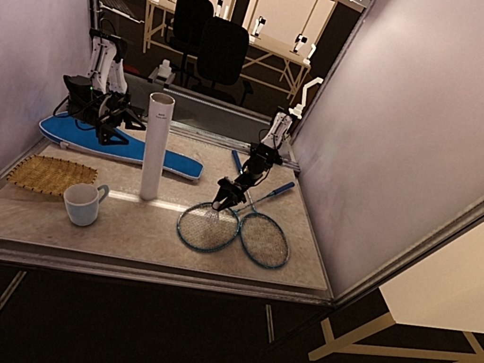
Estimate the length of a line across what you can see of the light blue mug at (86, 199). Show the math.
Real size ≈ 12.4 cm
Edges: (86, 183), (86, 224)
Size in pixels = 224 − 183 = 41 px
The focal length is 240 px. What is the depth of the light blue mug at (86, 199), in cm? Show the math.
Distance = focal length × real size ÷ size in pixels = 240 × 12.4 ÷ 41 = 72.6 cm
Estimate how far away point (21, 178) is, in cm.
76.0
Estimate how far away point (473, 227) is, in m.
0.546
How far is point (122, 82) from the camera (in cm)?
103.0
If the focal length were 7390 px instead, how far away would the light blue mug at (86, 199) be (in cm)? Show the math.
Distance = focal length × real size ÷ size in pixels = 7390 × 12.4 ÷ 41 = 2235.0 cm
